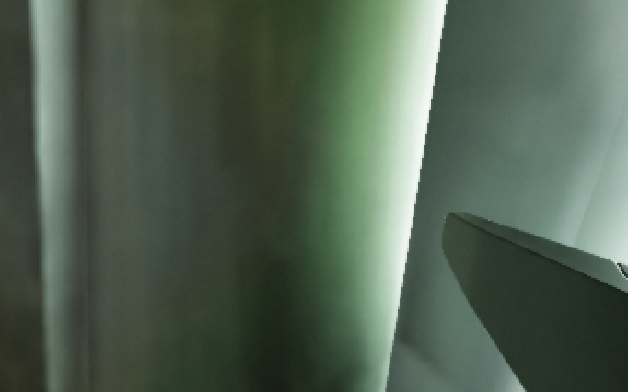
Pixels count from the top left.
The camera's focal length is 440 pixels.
Relative to the camera, pixel (x=337, y=288) sits at a depth of 5.9 centimeters.
In camera coordinates, pixel (x=244, y=341) has a depth of 5.8 centimeters.
In this image, the depth of pixel (x=555, y=367) is roughly 9.0 centimeters.
Pixel (x=566, y=271) and pixel (x=185, y=265) differ in depth, and the closer of them is pixel (x=185, y=265).
The camera is separated from pixel (x=588, y=348) by 8.3 centimeters.
